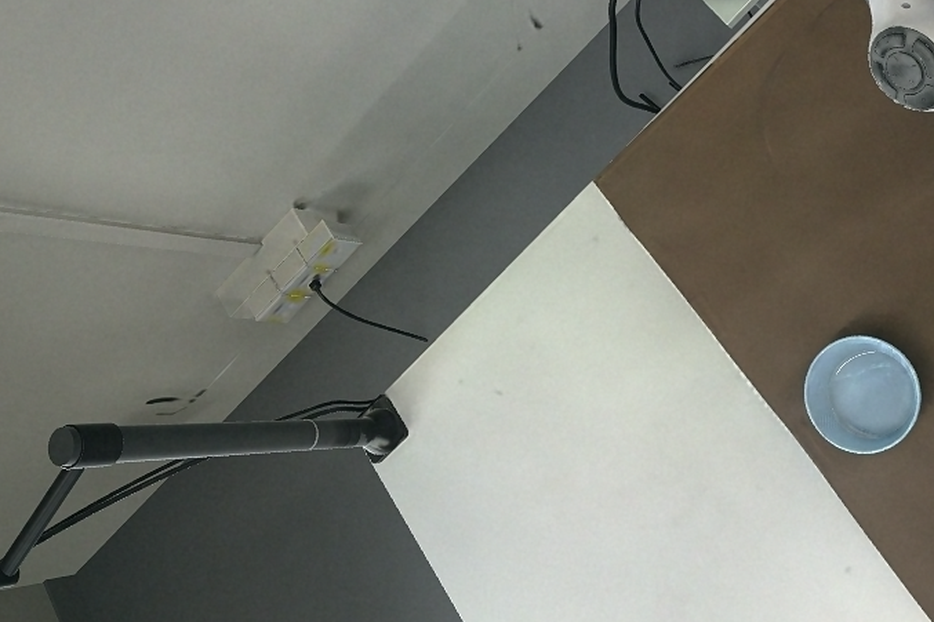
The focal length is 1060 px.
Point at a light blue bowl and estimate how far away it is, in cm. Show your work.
Location: (868, 389)
Opposite edges: (819, 351), (904, 436)
Size in the image = sqrt((904 - 819)^2 + (436 - 351)^2) = 120 px
True size: about 12.1 cm
Distance = focal length * true size / size in the image = 1060 * 12.1 / 120 = 106.9 cm
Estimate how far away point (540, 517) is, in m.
1.30
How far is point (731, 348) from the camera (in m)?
1.22
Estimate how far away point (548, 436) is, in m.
1.31
